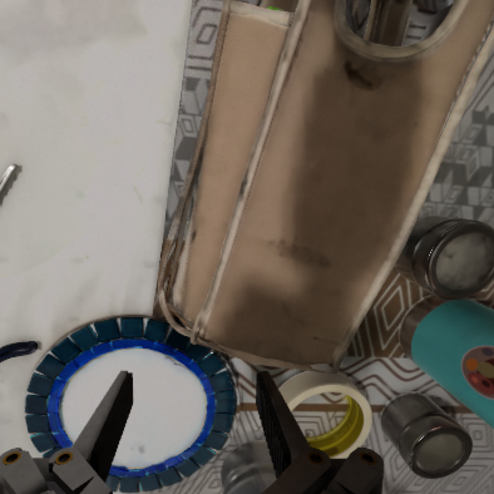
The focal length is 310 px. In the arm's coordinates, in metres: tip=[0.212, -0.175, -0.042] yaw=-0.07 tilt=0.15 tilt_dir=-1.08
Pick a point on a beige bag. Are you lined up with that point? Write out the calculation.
Beige bag: pixel (312, 233)
Spot straight below the gripper: (191, 335)
Offset right in the image: about 0.079 m
Offset up in the image: about 0.089 m
Image right, in the arm's axes = (cos(yaw), sin(yaw)) = (cos(-0.07), sin(-0.07)) = (0.998, -0.070)
Image up, in the arm's axes = (-sin(yaw), cos(yaw)) = (0.070, 0.998)
Move = offset right * image right + offset up * image up = 0.079 * (0.998, -0.070) + 0.089 * (0.070, 0.998) = (0.085, 0.083) m
New position = tip + move = (0.212, -0.175) + (0.085, 0.083) = (0.297, -0.092) m
Length of the move = sqrt(0.085^2 + 0.083^2) = 0.119 m
Lined up (within 0.02 m)? 0.119 >= 0.02, so no
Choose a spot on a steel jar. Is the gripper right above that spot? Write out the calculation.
Steel jar: pixel (421, 423)
Spot straight below the gripper: (191, 335)
Offset right in the image: about 0.219 m
Offset up in the image: about -0.105 m
Image right, in the arm's axes = (cos(yaw), sin(yaw)) = (cos(-0.07), sin(-0.07)) = (0.998, -0.070)
Image up, in the arm's axes = (-sin(yaw), cos(yaw)) = (0.070, 0.998)
Move = offset right * image right + offset up * image up = 0.219 * (0.998, -0.070) + (-0.105) * (0.070, 0.998) = (0.211, -0.120) m
New position = tip + move = (0.212, -0.175) + (0.211, -0.120) = (0.423, -0.295) m
Length of the move = sqrt(0.211^2 + (-0.120)^2) = 0.243 m
Lined up (within 0.02 m)? 0.243 >= 0.02, so no
